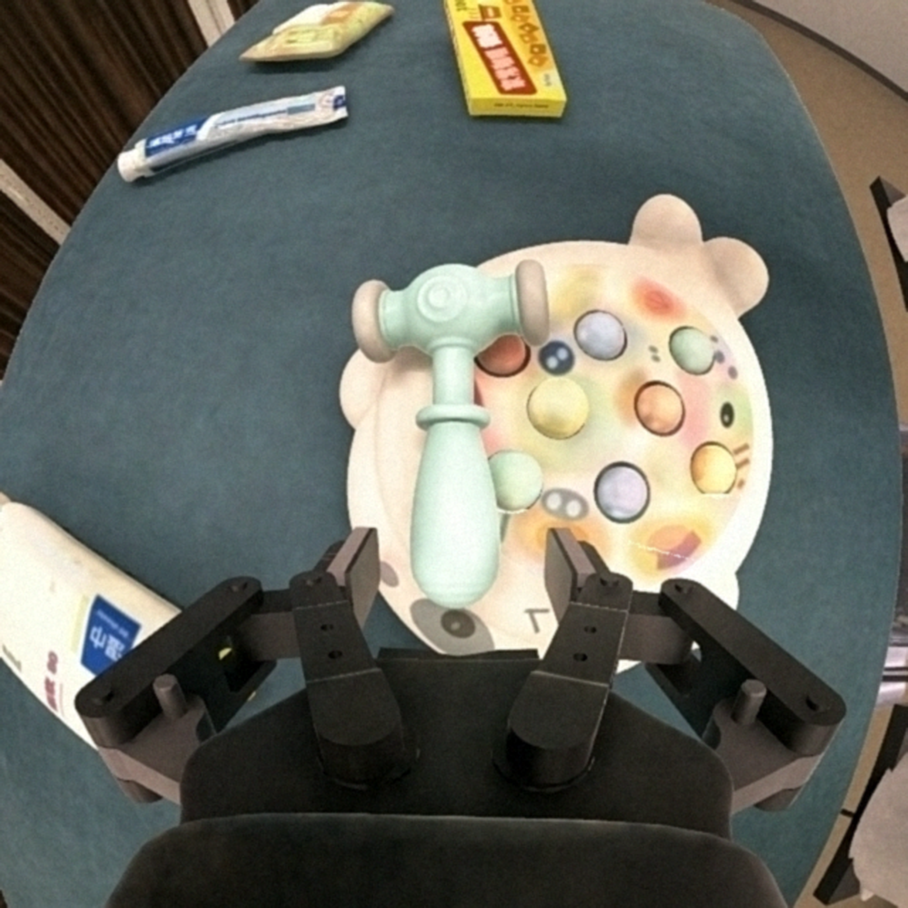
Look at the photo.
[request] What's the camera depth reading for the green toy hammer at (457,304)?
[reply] 15.1 centimetres
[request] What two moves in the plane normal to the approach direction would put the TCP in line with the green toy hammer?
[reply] left: 0.2 centimetres, up: 8.3 centimetres
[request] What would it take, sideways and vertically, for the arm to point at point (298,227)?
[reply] left: 10.7 centimetres, up: 15.4 centimetres
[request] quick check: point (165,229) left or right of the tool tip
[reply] left
